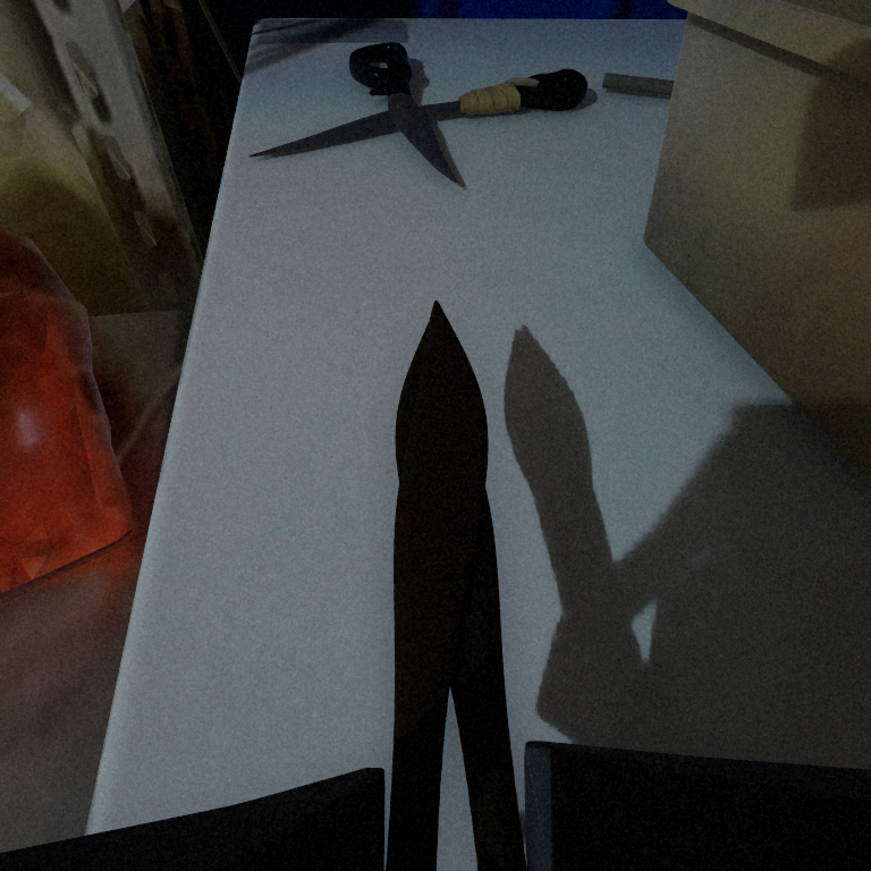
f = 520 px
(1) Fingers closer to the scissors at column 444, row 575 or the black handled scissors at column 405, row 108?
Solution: The scissors
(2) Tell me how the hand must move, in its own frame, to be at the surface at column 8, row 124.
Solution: 0.227 meters left, 0.235 meters up and 0.180 meters forward
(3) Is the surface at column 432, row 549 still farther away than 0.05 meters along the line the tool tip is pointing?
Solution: No
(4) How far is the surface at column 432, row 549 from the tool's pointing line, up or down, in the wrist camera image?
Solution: 0.030 meters up
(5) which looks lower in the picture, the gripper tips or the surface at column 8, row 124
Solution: The gripper tips
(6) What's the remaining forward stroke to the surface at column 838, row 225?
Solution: 0.052 meters
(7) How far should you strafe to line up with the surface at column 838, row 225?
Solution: 0.098 meters right
